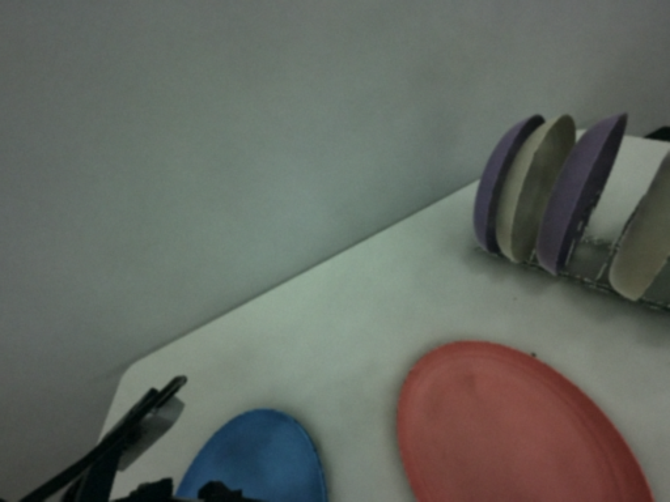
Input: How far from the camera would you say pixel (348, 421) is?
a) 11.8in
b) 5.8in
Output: a)
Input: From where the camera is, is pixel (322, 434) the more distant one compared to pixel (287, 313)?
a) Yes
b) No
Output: b)
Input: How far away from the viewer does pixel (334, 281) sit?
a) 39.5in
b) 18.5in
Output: b)
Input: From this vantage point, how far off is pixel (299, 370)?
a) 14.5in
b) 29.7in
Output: a)
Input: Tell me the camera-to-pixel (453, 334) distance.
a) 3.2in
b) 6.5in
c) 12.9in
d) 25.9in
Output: c)
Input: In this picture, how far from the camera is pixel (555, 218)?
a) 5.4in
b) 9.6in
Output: b)
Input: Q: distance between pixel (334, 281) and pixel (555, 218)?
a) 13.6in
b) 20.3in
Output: a)
